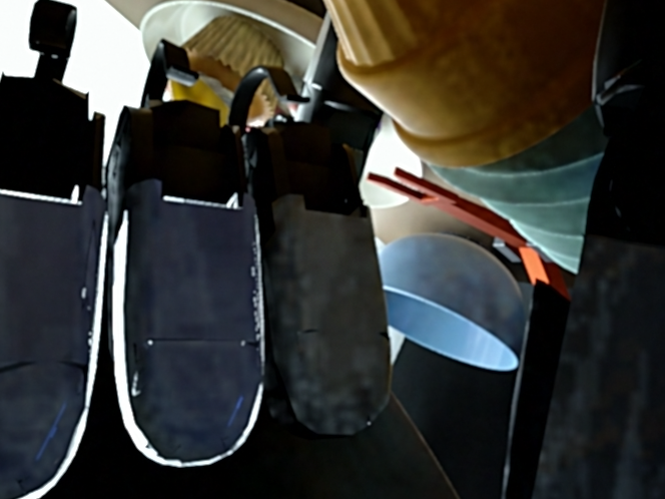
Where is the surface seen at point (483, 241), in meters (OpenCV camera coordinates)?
(0.121, -0.006, 0.470)

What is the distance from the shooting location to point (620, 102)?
0.245ft

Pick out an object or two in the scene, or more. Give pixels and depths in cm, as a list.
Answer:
- blue bowl (454, 286): 41.7 cm

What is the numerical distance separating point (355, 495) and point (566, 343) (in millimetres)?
50

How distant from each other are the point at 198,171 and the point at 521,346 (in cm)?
40.7

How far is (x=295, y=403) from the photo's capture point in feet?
0.244

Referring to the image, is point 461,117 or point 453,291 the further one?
point 453,291

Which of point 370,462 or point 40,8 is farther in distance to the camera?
point 370,462

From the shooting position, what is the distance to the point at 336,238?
0.269 feet

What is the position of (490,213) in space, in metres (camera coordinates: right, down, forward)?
(0.072, -0.016, 0.267)

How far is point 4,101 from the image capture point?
0.239 feet

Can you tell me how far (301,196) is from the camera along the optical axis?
0.271ft

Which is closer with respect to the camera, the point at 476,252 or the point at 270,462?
the point at 270,462

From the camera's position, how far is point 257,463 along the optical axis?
0.318 feet

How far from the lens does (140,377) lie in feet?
0.201

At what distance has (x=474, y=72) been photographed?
90mm

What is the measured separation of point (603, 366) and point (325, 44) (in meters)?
0.098

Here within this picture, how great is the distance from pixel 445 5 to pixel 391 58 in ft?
0.041
